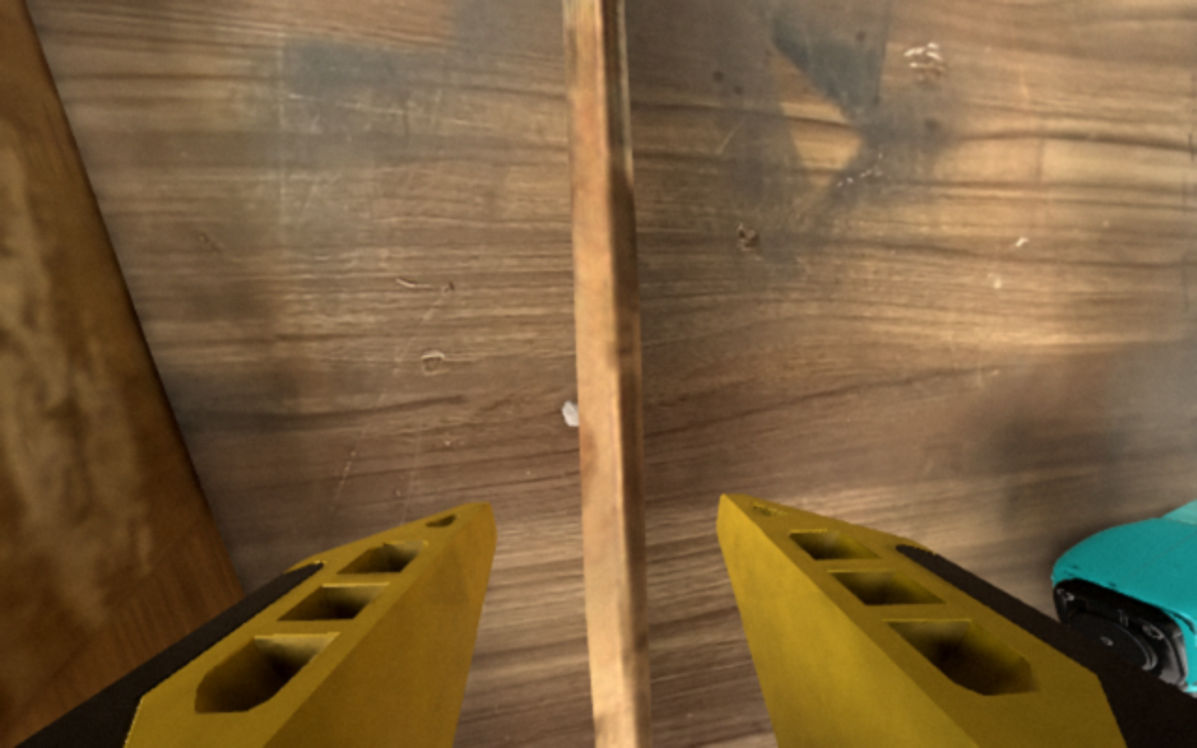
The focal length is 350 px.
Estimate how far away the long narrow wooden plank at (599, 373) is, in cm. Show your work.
Actual span ≈ 2.4 cm
Edge pixels: (577, 375), (641, 372)
Span in pixels = √((641 − 577)² + (375 − 372)²) = 64 px
Distance from the camera = focal length × actual span / span in pixels = 350 × 2.4 / 64 = 13.1 cm
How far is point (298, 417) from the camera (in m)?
0.205
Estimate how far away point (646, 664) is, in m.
0.133
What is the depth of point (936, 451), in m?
0.269
